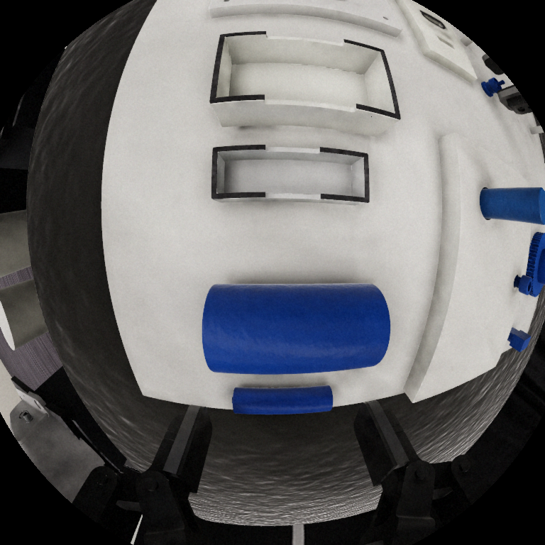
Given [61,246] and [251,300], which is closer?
[251,300]

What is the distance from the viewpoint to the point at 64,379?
19.8cm

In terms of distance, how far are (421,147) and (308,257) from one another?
80 millimetres

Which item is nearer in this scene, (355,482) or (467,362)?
(467,362)

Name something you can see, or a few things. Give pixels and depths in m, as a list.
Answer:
- thick blue cylinder (239,315): 0.058 m
- blue peg (489,201): 0.057 m
- thin blue cylinder (282,402): 0.087 m

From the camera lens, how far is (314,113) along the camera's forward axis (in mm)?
58

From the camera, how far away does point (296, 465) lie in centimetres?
13.2

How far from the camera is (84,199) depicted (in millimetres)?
79

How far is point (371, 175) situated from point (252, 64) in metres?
0.074

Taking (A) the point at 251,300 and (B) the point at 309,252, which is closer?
(A) the point at 251,300

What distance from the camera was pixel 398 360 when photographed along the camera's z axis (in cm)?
9.7

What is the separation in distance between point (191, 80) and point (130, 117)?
0.034 meters

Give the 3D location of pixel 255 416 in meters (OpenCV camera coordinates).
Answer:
(-0.011, 0.092, 0.112)

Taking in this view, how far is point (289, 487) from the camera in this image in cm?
14.9

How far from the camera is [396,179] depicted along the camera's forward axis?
0.075 m

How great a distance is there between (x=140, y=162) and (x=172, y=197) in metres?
0.026

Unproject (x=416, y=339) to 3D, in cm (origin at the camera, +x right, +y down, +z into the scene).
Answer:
(8.0, 3.7, 9.4)

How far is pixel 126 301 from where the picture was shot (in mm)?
87
